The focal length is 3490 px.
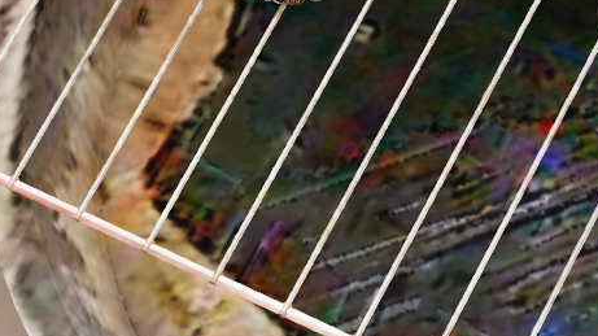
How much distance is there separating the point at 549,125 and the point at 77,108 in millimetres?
170

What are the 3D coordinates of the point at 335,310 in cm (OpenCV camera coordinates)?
(1.3, 5.1, 123.7)

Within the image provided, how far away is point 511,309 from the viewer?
4.053 feet

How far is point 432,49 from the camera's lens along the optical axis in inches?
50.05

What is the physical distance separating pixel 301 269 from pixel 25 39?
0.128 meters

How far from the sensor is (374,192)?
4.104ft

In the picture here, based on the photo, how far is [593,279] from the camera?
123.6 cm

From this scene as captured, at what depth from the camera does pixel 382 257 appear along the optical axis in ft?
4.080

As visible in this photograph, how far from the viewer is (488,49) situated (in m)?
1.271

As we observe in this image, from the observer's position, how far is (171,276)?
1242 millimetres

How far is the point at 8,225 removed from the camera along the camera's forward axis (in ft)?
3.910

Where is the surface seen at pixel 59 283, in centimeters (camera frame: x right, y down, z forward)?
(-8.1, 3.9, 118.7)

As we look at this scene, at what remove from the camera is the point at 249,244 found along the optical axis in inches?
48.97

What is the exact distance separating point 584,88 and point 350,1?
0.303 feet

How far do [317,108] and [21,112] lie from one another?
0.117 meters

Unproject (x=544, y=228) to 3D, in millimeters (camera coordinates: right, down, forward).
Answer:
(88, 22, 1245)

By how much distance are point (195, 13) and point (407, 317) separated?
0.597 ft

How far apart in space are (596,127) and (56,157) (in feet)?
0.642
